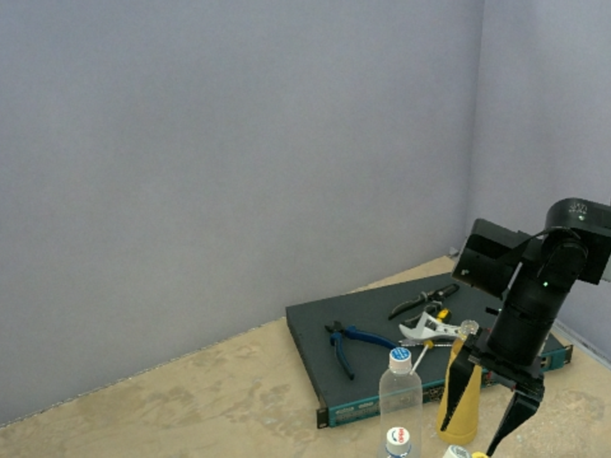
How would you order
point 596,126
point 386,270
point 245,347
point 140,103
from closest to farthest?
point 140,103 → point 596,126 → point 245,347 → point 386,270

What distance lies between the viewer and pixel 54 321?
1175mm

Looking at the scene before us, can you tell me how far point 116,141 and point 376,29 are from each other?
0.497 meters

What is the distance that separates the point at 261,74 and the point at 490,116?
20.28 inches

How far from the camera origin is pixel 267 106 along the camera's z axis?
1.195 m

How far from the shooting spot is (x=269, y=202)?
1.284 metres

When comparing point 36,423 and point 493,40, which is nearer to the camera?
point 36,423

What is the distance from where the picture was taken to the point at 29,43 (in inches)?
38.29

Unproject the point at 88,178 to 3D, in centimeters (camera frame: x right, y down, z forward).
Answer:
(-33.8, -7.9, 109.7)

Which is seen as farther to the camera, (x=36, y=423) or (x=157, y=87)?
(x=36, y=423)

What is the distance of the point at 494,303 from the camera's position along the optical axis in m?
1.326

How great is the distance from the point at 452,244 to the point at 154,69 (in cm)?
82.1

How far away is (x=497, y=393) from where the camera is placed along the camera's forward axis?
3.871 feet

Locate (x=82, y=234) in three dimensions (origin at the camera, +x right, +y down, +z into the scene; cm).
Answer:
(-35.9, 0.9, 113.2)

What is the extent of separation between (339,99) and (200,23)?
302mm

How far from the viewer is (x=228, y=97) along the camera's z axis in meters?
1.152

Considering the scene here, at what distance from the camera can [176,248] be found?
1229 mm

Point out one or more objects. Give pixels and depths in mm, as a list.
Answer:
- black wire stripper pliers [429, 308]: 1302 mm
- blue cutting pliers [387, 342]: 1224 mm
- adjustable wrench [424, 332]: 1209 mm
